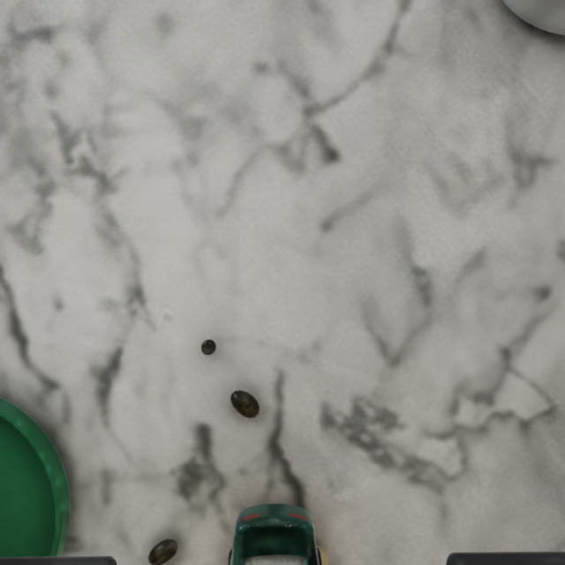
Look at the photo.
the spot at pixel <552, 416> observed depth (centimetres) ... 15.6
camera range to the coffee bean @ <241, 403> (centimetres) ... 15.0
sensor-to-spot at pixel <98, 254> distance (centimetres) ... 15.7
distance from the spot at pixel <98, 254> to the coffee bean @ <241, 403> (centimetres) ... 7.3
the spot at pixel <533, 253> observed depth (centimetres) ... 15.7
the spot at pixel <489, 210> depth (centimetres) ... 15.7
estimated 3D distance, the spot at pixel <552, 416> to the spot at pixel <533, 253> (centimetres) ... 5.8
